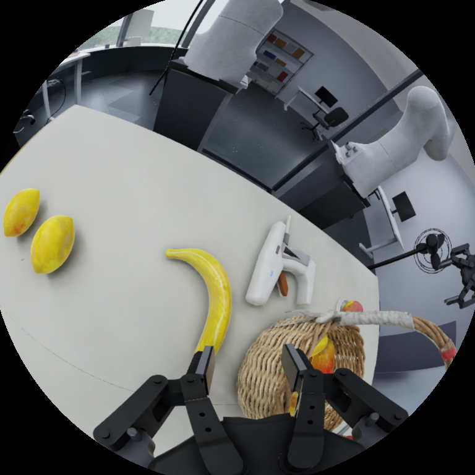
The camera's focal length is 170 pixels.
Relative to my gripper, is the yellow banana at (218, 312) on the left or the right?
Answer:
left
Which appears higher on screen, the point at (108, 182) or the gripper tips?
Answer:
the point at (108, 182)
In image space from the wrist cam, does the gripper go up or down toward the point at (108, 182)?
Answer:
up
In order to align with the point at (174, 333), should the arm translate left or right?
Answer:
left
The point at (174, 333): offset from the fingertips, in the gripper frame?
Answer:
left by 86 mm; down by 21 mm; forward by 66 mm
